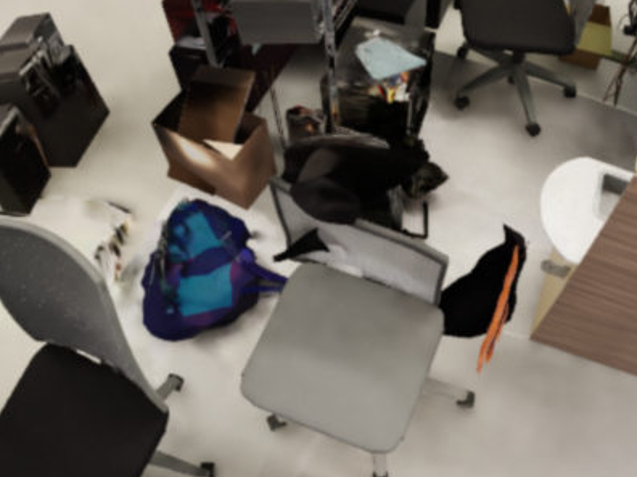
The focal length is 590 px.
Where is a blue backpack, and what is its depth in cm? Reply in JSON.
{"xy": [190, 275], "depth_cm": 211.0}
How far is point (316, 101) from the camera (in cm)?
261.5
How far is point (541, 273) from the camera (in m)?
2.090
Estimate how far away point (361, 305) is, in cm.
159.7
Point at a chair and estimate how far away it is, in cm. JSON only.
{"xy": [343, 328], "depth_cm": 156.9}
